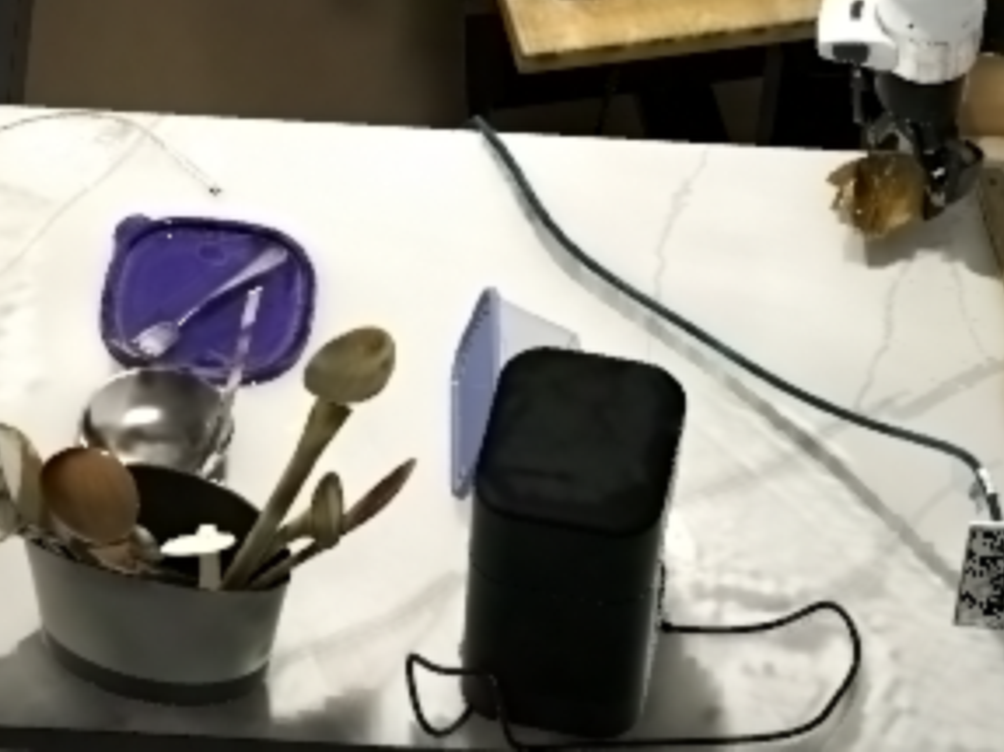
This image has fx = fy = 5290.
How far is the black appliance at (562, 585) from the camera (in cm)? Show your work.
Actual span ≈ 29.9 cm
Edges: (546, 730), (590, 353)
Span in pixels = sqrt((590 - 546)^2 + (730 - 353)^2) = 380 px
Depth = focal length * actual span / span in pixels = 5290 * 29.9 / 380 = 416.2 cm
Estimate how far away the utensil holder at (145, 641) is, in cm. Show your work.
Actual span ≈ 18.1 cm
Edges: (38, 614), (272, 644)
Span in pixels = sqrt((272 - 38)^2 + (644 - 614)^2) = 236 px
Depth = focal length * actual span / span in pixels = 5290 * 18.1 / 236 = 405.7 cm
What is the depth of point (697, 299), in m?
4.350
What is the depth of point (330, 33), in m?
5.799
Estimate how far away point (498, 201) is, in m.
4.415
